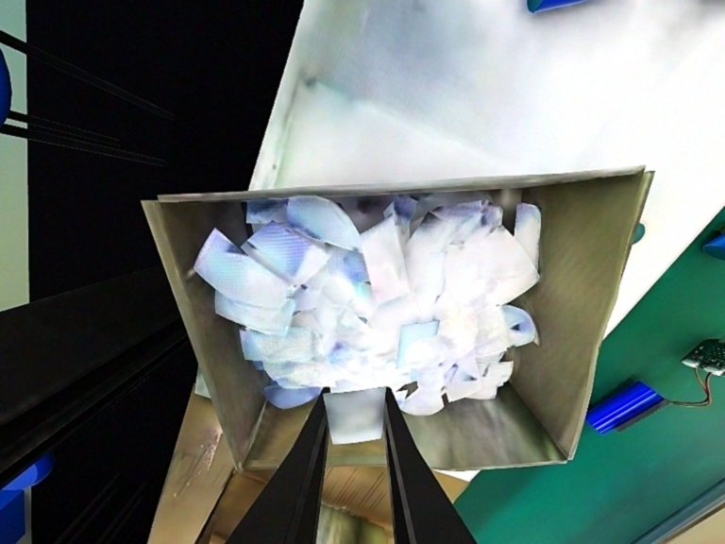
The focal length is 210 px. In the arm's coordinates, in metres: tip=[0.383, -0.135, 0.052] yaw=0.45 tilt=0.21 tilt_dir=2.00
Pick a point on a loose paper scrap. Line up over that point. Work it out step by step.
Loose paper scrap: pixel (463, 258)
Where the gripper would land: (358, 351)
Gap right in the picture ≈ 0.067 m
Gap up in the picture ≈ 0.062 m
Picture right, in the arm's axes = (cos(yaw), sin(yaw)) = (cos(0.45), sin(0.45)) = (0.900, 0.435)
Picture up, in the arm's axes = (-sin(yaw), cos(yaw)) = (-0.435, 0.900)
Move = gap right × picture right + gap up × picture up = 0.067 × (0.900, 0.435) + 0.062 × (-0.435, 0.900) = (0.033, 0.085) m
New position = tip + move = (0.383, -0.135) + (0.033, 0.085) = (0.416, -0.050) m
Length of the move = √(0.033² + 0.085²) = 0.091 m
Lined up before moving (within 0.02 m)? 0.091 ≥ 0.02, so no
